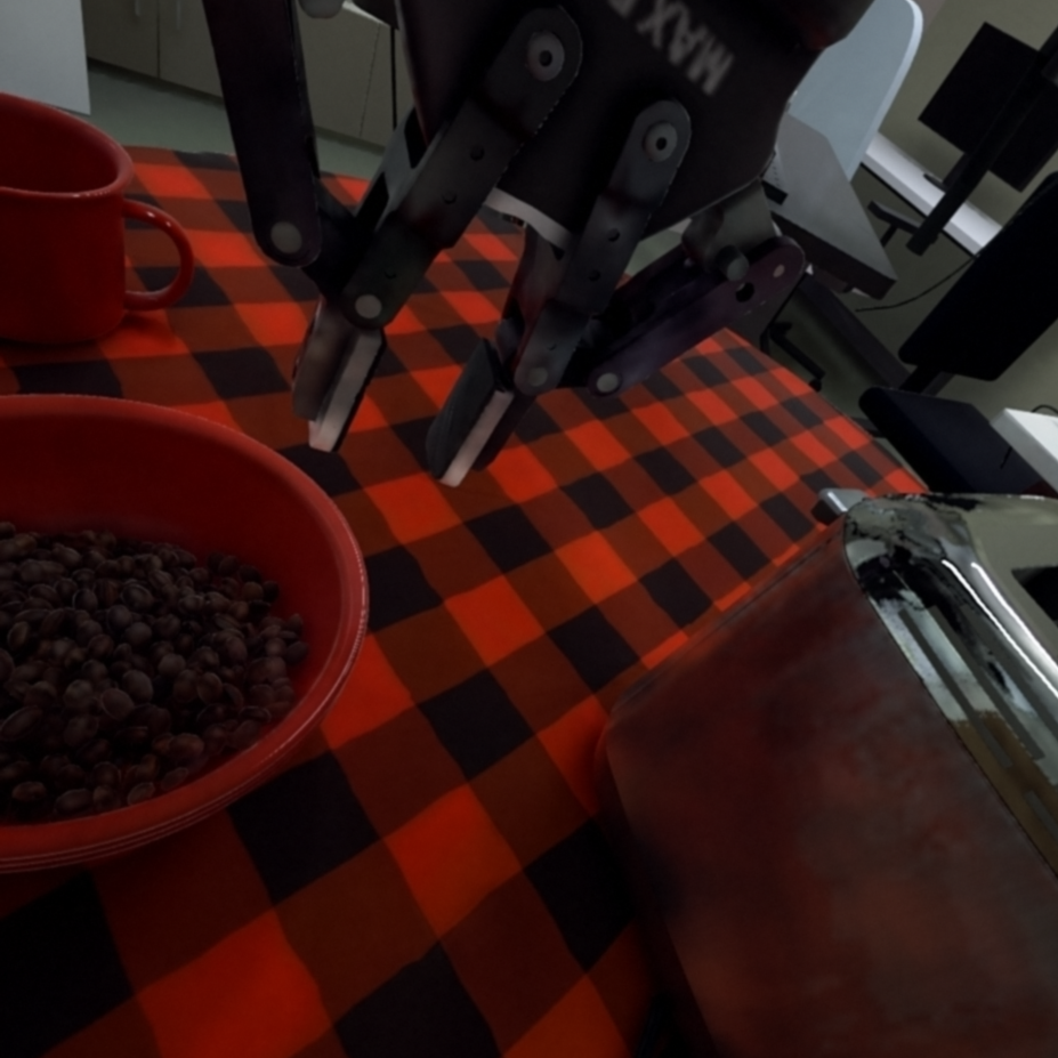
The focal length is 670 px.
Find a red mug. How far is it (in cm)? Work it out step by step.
Location: (80, 265)
Edges: (97, 128), (97, 336)
Apparent span = 336 − 128 = 208 px
Actual span ≈ 9.8 cm
Depth = focal length × actual span ÷ apparent span = 670 × 9.8 ÷ 208 = 31.6 cm
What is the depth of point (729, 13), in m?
0.118
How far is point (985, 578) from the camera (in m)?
0.169
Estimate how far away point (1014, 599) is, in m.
0.166
